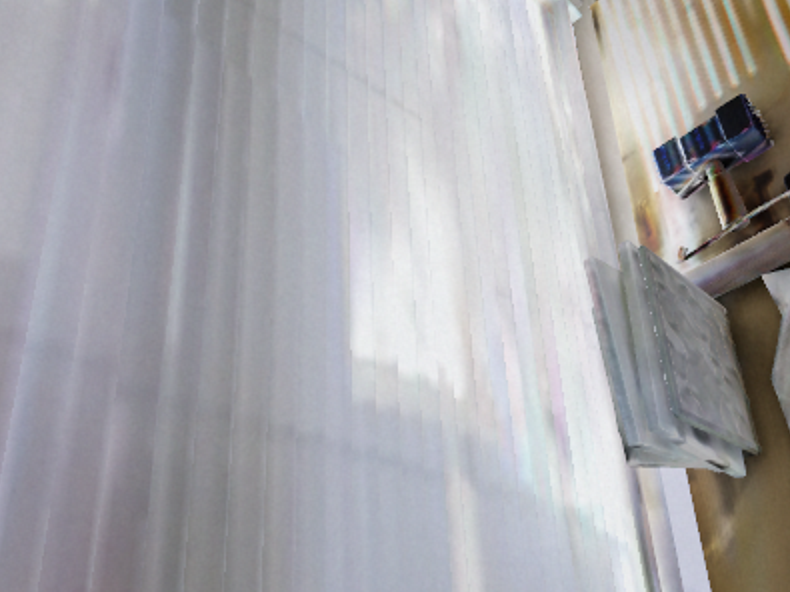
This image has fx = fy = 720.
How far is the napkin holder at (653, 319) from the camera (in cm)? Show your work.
Physical span ~ 18.9 cm
Edges: (640, 246), (697, 467)
Span in pixels = sqrt((697 - 640)**2 + (467 - 246)**2) = 228 px
Distance from the camera = focal length * physical span / span in pixels = 720 * 18.9 / 228 = 59.7 cm
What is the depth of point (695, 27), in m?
0.823
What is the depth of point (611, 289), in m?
0.577
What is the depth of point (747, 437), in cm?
63.7
